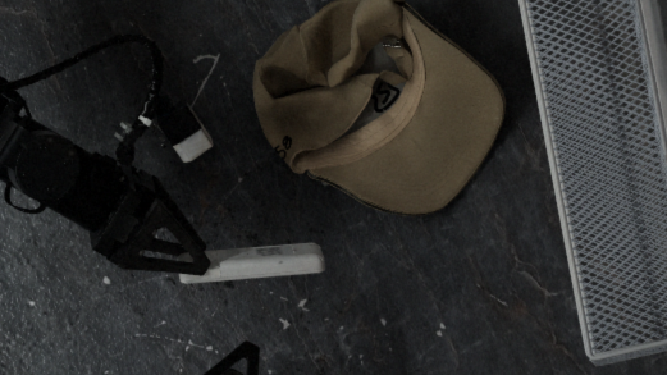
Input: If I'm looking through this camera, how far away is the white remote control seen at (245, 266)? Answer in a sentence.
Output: It's about 4.58 meters away.
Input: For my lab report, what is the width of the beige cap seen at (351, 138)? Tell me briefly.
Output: Somewhere near 0.22 meters.
